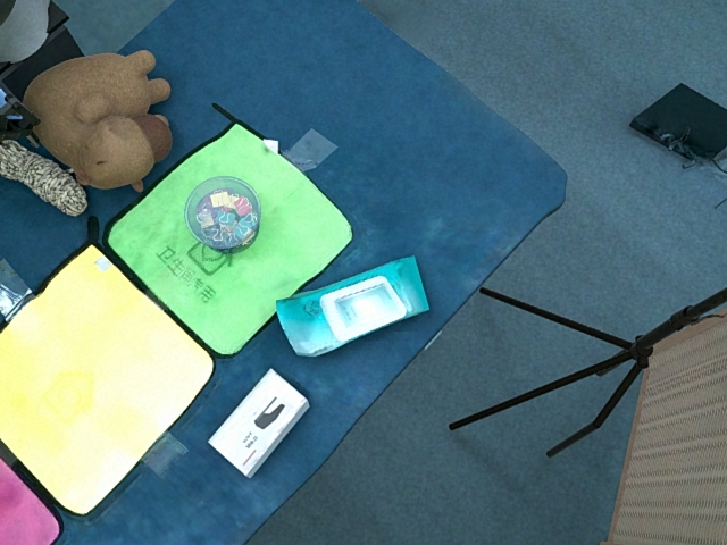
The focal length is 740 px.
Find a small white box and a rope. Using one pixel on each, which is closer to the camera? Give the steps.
Small white box: at (270, 427), depth ≈ 100.4 cm
Rope: at (11, 164), depth ≈ 114.1 cm
Depths: 100.4 < 114.1
Answer: small white box
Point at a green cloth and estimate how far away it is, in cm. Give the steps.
Pixel: (202, 296)
Opposite edges: (163, 302), (319, 132)
Span in pixels = √((319 − 163)² + (302 − 132)²) = 231 px
Physical span ≈ 36.1 cm
Distance = focal length × physical span ÷ span in pixels = 740 × 36.1 ÷ 231 = 115.6 cm
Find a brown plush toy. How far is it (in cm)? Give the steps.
Pixel: (86, 135)
Opposite edges: (93, 55), (104, 189)
Span in pixels = √((104 − 93)² + (189 − 55)²) = 134 px
Physical span ≈ 20.0 cm
Distance = focal length × physical span ÷ span in pixels = 740 × 20.0 ÷ 134 = 110.4 cm
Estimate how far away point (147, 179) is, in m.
1.170
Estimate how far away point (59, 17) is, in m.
1.250
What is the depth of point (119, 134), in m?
1.074
